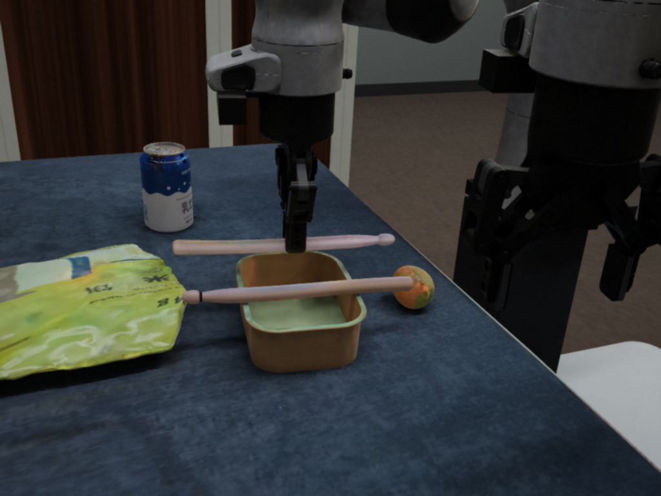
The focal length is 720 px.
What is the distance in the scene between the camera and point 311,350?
699 mm

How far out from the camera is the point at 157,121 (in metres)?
1.70

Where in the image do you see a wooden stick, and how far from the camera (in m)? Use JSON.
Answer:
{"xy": [181, 247], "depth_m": 0.746}

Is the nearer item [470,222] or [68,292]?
[470,222]

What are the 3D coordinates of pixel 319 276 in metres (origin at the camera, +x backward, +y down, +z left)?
(-0.840, 0.034, 0.013)

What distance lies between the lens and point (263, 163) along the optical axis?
1.26 metres

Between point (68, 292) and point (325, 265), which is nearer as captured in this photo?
point (68, 292)

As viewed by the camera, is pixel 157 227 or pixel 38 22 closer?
pixel 157 227

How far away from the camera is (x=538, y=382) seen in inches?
28.04

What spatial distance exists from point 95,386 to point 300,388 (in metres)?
0.19

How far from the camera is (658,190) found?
477mm

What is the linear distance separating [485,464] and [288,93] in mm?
370

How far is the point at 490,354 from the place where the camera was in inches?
29.64

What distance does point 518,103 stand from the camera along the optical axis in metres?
1.03

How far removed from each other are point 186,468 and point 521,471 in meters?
0.28

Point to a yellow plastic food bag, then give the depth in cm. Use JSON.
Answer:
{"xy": [87, 327], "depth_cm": 68.4}

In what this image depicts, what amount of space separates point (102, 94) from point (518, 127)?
38.77 inches

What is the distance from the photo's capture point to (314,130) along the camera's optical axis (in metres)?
0.69

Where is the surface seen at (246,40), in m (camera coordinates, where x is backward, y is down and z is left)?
(-1.759, -0.511, 0.207)
